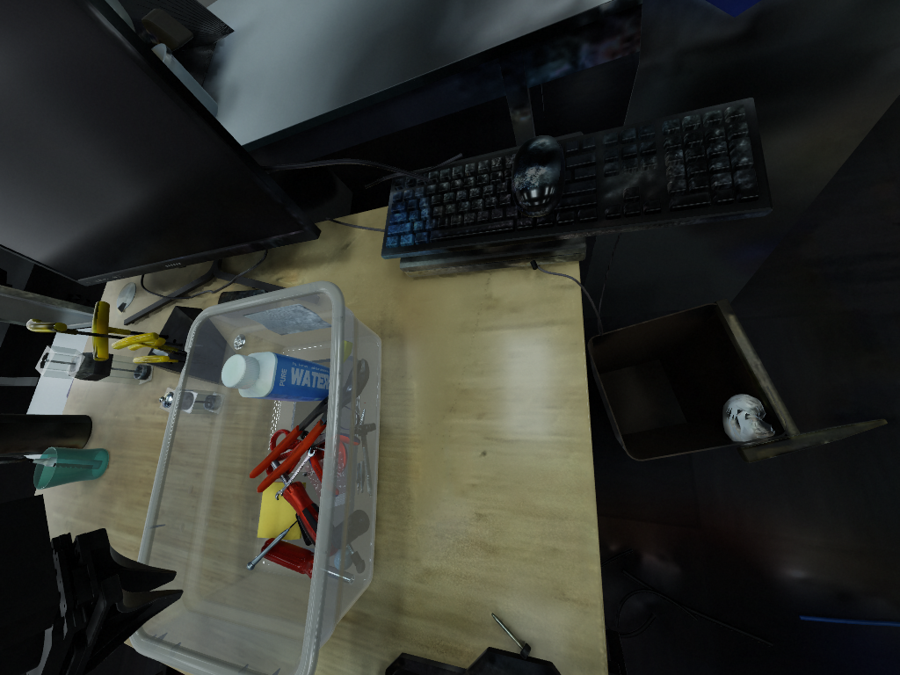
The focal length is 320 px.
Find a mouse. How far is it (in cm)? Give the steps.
Position in the image: (530, 199)
Edges: (511, 176), (565, 176)
Size in the image = 565 - 511 = 54 px
Physical size ~ 6.0 cm
Distance from the camera = focal length * physical size / size in the image = 320 * 6.0 / 54 = 35.6 cm
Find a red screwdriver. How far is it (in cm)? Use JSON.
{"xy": [301, 563], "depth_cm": 41.8}
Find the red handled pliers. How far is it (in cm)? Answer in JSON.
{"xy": [294, 433], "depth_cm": 47.6}
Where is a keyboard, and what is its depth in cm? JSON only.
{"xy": [601, 177], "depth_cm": 36.9}
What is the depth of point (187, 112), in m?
0.338
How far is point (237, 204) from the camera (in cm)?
45.5
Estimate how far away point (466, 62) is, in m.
0.603
